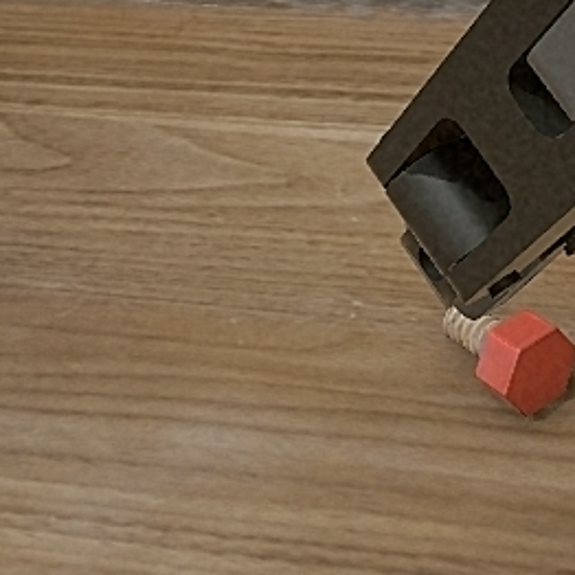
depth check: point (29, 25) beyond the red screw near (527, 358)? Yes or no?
Yes.

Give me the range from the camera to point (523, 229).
0.162 m.

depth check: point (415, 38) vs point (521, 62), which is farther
Point (415, 38).

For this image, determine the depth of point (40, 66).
0.465 m.

